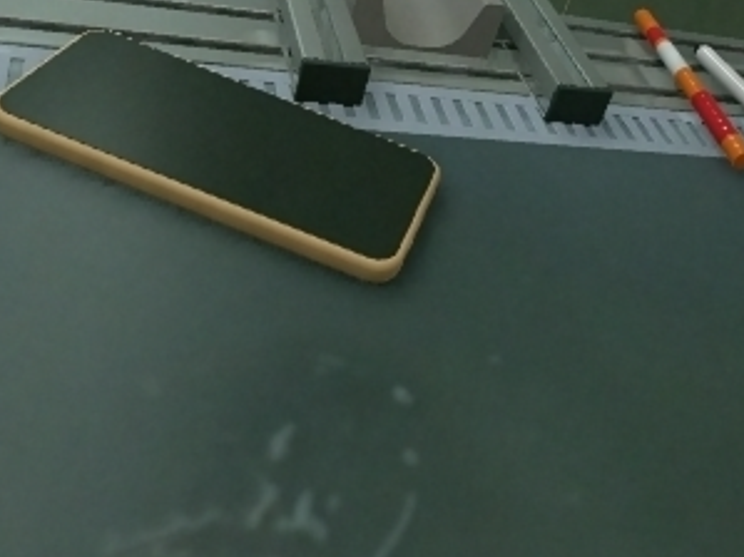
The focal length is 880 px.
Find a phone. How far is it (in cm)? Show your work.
Location: (220, 175)
Endpoints: (29, 71), (417, 226)
Size in pixels = √((417 - 29)² + (226 - 71)²) = 418 px
Actual size ≈ 15.4 cm
Depth = focal length × actual size / size in pixels = 880 × 15.4 / 418 = 32.4 cm
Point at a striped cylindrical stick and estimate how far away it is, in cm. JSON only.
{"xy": [653, 31], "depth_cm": 51.9}
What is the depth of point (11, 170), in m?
0.300
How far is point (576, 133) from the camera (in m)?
0.425
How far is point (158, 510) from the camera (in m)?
0.224
